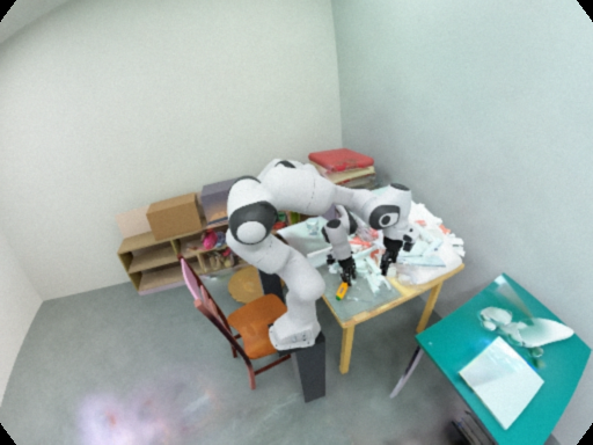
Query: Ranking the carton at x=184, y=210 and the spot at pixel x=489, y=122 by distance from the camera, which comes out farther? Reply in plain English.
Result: Of the pair the carton at x=184, y=210 and the spot at pixel x=489, y=122, the one farther out is the carton at x=184, y=210.
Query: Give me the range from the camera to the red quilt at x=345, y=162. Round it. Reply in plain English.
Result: The red quilt at x=345, y=162 sits 1.8 m from the camera.
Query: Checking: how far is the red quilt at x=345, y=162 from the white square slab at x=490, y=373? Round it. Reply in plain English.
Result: Taking depth into account, the red quilt at x=345, y=162 and the white square slab at x=490, y=373 are 1.6 m apart.
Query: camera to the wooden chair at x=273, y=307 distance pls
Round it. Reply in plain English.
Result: The wooden chair at x=273, y=307 sits 1.5 m from the camera.
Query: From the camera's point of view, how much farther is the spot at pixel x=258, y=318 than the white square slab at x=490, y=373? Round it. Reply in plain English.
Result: The offset in depth of the spot at pixel x=258, y=318 relative to the white square slab at x=490, y=373 is 0.9 m.
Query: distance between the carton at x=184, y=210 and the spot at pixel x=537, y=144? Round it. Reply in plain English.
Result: The carton at x=184, y=210 and the spot at pixel x=537, y=144 sit about 2.6 m from each other.
